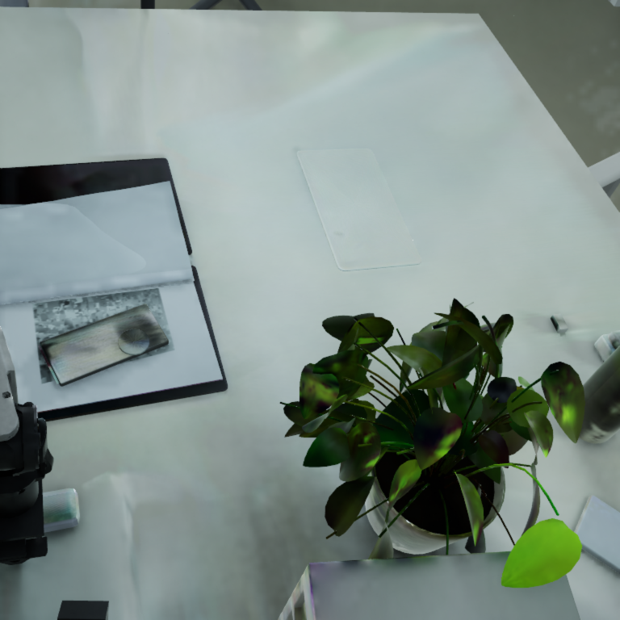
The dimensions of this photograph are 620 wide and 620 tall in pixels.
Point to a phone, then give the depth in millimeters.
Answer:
(115,343), 1004 millimeters

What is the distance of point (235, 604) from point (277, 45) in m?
1.169

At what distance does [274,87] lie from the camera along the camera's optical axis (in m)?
1.457

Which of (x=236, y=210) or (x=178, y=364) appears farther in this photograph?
(x=236, y=210)

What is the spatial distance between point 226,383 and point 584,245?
0.748 meters

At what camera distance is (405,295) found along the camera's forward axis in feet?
3.865

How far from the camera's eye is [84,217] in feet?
3.680

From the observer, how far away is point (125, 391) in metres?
0.974

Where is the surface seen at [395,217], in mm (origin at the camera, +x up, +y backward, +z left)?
(167, -1284, -154)

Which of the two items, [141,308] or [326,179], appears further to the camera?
[326,179]

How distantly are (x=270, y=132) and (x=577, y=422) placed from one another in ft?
2.886

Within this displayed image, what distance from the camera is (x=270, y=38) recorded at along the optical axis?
5.126 feet

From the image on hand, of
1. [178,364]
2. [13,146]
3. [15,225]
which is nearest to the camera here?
[178,364]

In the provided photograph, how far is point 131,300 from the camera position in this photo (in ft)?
3.499

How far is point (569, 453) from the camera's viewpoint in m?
1.048

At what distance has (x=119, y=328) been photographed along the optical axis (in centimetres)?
102.0

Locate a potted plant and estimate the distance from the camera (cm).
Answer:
(415, 471), 72.0 cm

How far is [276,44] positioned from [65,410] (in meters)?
0.971

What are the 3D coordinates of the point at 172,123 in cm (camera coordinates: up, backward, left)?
(35.2, -133.4, 25.9)
